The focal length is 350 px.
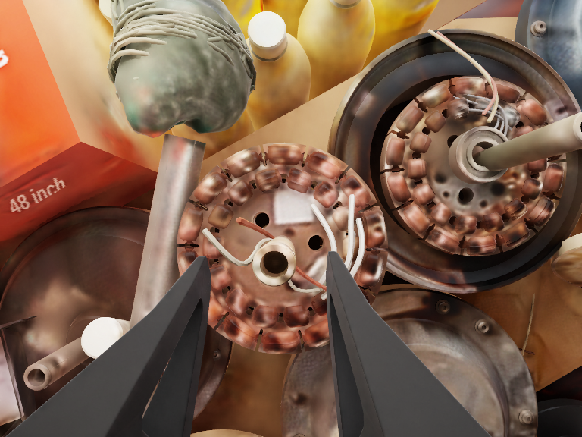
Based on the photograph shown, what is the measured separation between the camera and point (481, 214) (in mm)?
238

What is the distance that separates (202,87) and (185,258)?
0.328 ft

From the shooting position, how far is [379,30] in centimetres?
37.8

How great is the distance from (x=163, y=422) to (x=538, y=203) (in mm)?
252

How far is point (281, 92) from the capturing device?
12.82 inches

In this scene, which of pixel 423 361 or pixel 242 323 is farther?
pixel 423 361

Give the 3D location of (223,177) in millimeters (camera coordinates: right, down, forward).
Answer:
(-41, -25, 215)

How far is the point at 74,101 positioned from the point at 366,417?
23.1 cm

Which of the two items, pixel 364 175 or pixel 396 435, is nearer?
pixel 396 435

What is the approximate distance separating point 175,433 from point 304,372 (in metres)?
0.17

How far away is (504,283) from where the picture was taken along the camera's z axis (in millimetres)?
245

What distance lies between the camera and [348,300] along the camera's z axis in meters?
0.10

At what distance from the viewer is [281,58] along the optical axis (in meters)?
0.30

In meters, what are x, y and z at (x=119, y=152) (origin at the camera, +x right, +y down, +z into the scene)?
(-0.120, -0.046, 0.248)

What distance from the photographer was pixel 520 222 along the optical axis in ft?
0.78

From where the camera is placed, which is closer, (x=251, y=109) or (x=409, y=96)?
(x=409, y=96)

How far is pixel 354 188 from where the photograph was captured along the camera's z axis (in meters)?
0.21
